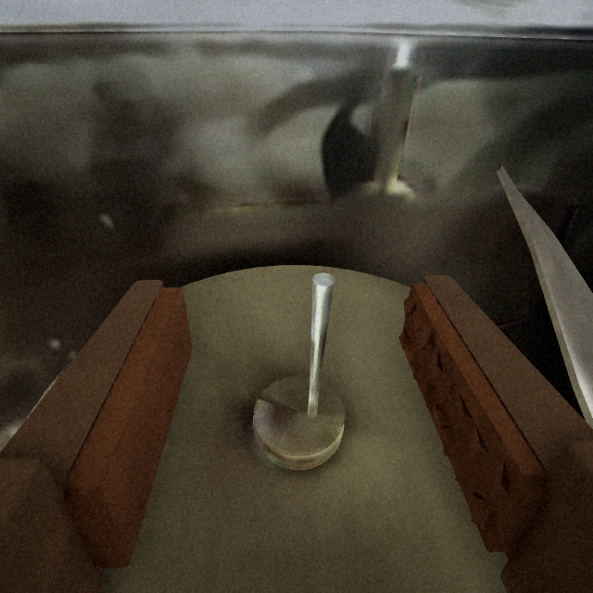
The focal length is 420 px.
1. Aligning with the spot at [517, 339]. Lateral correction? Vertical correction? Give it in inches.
About 3.2 in right and 2.0 in down.
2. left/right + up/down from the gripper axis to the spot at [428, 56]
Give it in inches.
In the gripper's frame, pointing the fingers straight at the spot at [428, 56] calls for a shift of 1.4 in right and 1.4 in up.
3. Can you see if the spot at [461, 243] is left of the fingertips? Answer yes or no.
No.
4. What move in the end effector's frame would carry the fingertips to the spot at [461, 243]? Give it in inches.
Go 2.3 in right, 0.7 in down and 2.7 in forward.
